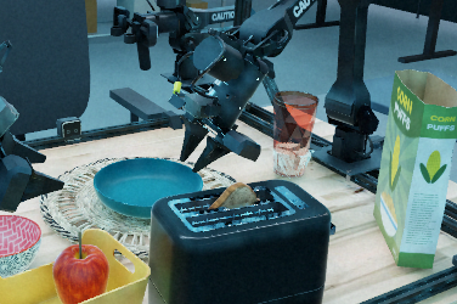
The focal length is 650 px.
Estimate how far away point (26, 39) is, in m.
2.043
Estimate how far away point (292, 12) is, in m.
1.085
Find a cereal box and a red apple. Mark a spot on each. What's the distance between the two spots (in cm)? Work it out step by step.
Cereal box: at (404, 168), depth ≈ 98.3 cm
Red apple: at (73, 286), depth ≈ 83.0 cm
Gap across the image ≈ 49.7 cm
Depth gap = 98.3 − 83.0 = 15.3 cm
Total distance = √(gap across the image² + depth gap²) = √(49.7² + 15.3²) = 52.0 cm
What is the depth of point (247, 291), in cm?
79.3
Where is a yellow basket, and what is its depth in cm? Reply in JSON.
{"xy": [26, 303], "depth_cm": 87.4}
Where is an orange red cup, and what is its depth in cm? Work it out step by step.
Location: (299, 110)
Opposite edges: (296, 91), (296, 177)
Size in the image = 177 − 91 = 86 px
Physical size ≈ 17.2 cm
Distance from the camera = focal length × physical size / size in the image = 650 × 17.2 / 86 = 130.0 cm
